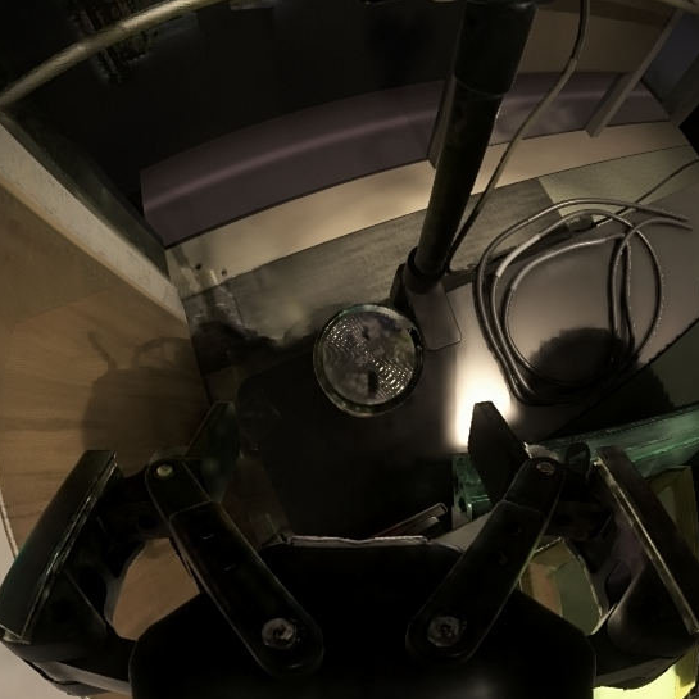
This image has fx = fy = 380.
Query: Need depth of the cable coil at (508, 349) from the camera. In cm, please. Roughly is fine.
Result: Roughly 26 cm
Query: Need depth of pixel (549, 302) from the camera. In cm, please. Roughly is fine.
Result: Roughly 28 cm
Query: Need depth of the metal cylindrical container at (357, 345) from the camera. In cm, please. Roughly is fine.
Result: Roughly 21 cm
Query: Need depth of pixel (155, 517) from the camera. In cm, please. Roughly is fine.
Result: Roughly 9 cm
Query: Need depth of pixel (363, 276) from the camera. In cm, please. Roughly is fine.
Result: Roughly 128 cm
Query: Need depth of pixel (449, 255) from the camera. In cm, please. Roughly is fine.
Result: Roughly 23 cm
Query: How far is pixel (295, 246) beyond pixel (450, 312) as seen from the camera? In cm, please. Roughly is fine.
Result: Roughly 102 cm
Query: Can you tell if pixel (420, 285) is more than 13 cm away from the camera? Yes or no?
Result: Yes
